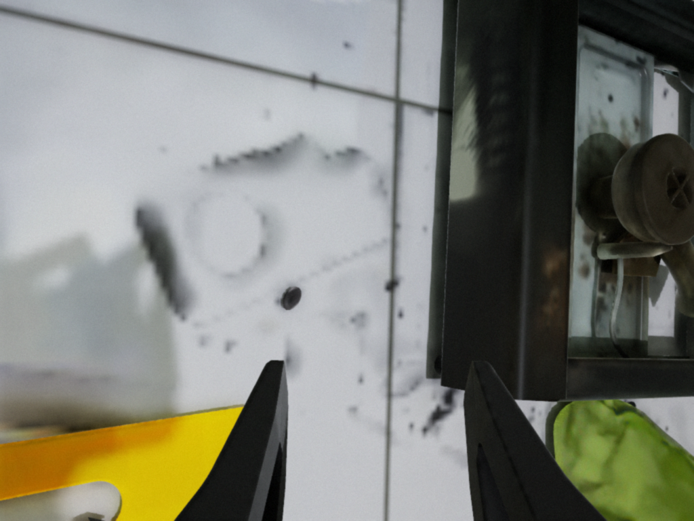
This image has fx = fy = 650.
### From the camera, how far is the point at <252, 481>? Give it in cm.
9.5 centimeters

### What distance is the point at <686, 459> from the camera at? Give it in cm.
47.2 centimeters

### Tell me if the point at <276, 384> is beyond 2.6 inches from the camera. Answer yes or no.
yes

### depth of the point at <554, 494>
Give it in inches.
3.6 inches

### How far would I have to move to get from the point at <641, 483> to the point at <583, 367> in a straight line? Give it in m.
0.148 meters

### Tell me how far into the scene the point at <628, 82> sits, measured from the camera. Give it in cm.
48.2 centimeters

